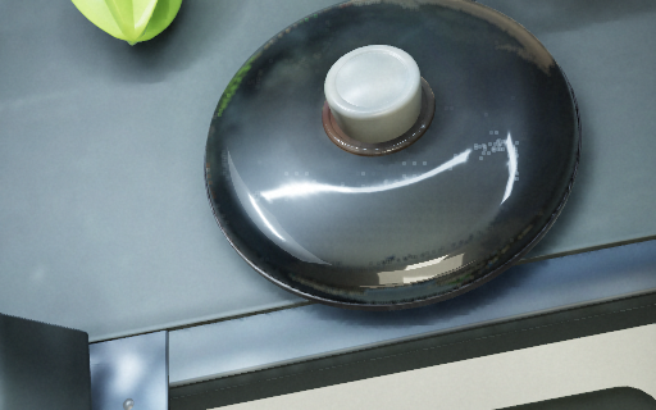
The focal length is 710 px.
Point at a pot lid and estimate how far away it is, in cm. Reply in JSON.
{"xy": [410, 214], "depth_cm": 18.8}
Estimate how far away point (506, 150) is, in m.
0.192
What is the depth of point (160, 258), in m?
0.216
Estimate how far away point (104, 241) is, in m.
0.223
